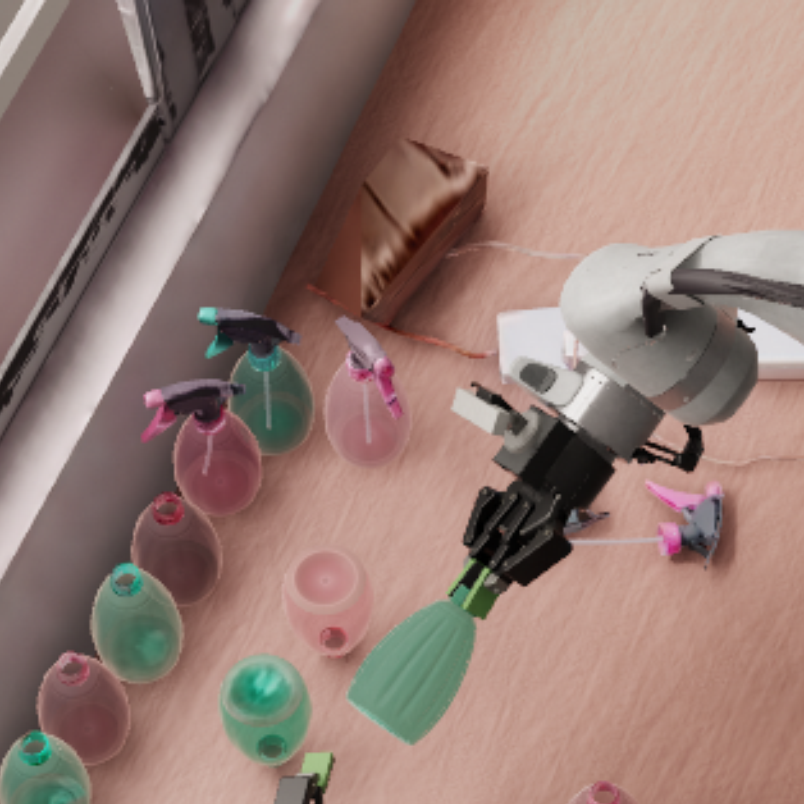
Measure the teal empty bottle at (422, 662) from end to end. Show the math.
Physical span ≈ 12.5 cm
Endpoints: (376, 724), (463, 608)
Span in pixels = √((463 − 376)² + (724 − 608)²) = 145 px
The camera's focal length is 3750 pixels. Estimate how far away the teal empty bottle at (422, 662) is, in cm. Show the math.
Distance from the camera = focal length × physical span ÷ span in pixels = 3750 × 12.5 ÷ 145 = 323.3 cm
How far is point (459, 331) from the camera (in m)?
3.649
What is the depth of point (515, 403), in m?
3.609
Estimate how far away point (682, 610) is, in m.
3.500
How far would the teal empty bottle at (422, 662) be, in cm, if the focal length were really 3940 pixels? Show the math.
Distance from the camera = focal length × physical span ÷ span in pixels = 3940 × 12.5 ÷ 145 = 339.7 cm
